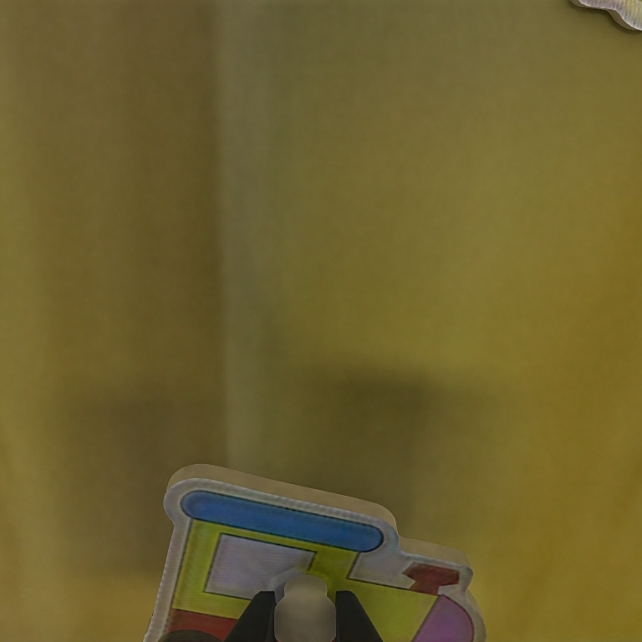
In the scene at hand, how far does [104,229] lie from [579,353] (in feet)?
0.366

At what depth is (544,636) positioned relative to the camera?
188 mm

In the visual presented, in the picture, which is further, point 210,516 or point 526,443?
point 526,443

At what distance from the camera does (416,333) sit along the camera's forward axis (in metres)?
0.131

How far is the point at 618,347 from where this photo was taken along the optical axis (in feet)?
0.439

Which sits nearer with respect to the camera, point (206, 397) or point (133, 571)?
point (206, 397)

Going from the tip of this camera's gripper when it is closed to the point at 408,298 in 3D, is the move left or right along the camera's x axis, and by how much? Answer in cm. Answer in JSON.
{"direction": "right", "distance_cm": 2.2}

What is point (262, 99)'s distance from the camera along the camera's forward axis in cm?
10.6

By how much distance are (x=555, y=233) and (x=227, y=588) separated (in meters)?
0.097

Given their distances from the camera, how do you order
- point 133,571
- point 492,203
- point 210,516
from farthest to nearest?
point 133,571
point 492,203
point 210,516

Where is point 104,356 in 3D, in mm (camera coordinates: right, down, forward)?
(-51, 8, 132)

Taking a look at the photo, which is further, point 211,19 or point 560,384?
point 560,384

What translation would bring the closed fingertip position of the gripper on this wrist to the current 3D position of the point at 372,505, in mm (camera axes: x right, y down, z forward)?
(12, -21, -3)

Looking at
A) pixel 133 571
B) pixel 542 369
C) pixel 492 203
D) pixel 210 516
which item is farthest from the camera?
pixel 133 571

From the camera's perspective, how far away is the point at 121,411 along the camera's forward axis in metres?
0.140

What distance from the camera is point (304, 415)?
141 millimetres

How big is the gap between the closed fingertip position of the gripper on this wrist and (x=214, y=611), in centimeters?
1.9

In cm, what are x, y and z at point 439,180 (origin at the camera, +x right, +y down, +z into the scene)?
(2.4, -2.8, 11.4)

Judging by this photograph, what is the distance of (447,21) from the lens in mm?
100

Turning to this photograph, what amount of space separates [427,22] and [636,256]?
6.7cm

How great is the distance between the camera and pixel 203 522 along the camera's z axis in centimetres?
9.6

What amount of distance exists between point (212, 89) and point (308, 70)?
0.018 meters

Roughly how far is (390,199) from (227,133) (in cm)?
3.5

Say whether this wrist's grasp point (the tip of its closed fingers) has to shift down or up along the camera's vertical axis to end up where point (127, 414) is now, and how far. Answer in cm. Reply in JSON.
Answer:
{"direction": "up", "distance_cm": 3.0}

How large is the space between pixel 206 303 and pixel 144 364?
0.075ft

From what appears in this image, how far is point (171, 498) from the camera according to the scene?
9.3cm

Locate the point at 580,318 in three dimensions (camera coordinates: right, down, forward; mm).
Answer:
(60, -1, 130)
